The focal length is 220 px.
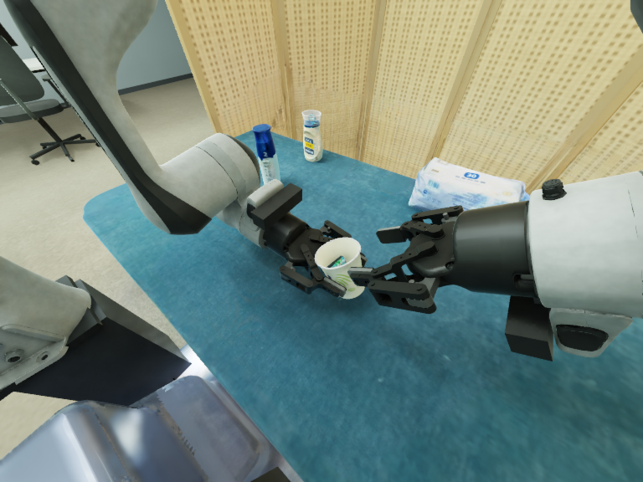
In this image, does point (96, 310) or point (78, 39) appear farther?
point (96, 310)

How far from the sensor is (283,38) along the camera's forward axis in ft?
3.23

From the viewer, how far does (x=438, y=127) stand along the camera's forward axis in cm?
112.7

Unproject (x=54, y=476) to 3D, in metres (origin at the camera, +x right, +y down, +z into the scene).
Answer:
(-0.300, 0.265, 0.247)

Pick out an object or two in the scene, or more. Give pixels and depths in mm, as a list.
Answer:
- white bottle (311, 136): 703 mm

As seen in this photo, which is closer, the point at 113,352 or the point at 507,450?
the point at 507,450

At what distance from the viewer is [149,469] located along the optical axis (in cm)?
28.9

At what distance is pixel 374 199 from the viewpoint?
61.6 cm

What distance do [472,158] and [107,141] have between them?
1.32 metres

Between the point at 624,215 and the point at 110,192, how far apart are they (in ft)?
3.22

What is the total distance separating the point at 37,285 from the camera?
34.6 cm

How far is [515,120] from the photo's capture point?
0.89 m

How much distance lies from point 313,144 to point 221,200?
0.48m

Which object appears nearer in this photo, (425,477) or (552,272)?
(552,272)

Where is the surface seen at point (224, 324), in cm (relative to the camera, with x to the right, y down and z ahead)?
(-17.1, 14.7, 38.9)

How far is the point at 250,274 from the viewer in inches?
18.01

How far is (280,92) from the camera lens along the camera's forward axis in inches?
43.29

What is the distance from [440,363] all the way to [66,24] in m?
0.56
